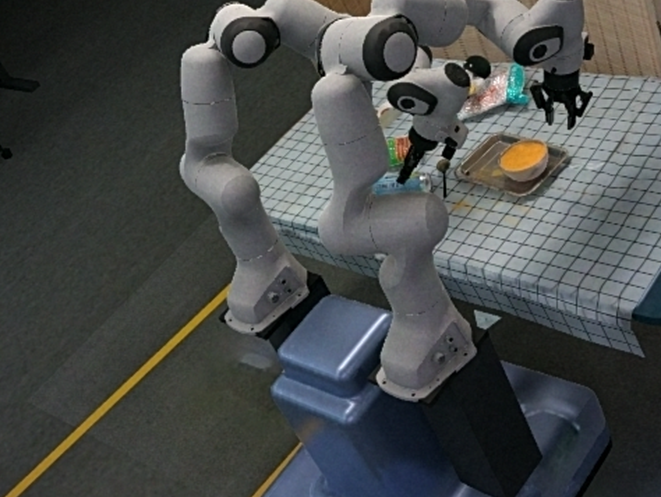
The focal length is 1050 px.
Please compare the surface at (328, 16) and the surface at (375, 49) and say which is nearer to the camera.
surface at (375, 49)
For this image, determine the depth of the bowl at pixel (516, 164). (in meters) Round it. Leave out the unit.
2.4
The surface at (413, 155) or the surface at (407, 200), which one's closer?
surface at (407, 200)
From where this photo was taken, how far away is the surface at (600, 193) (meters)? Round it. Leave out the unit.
2.3
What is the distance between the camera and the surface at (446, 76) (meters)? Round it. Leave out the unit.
2.3
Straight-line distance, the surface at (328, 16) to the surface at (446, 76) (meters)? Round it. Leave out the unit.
0.3
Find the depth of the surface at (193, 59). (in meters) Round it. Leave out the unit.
2.1
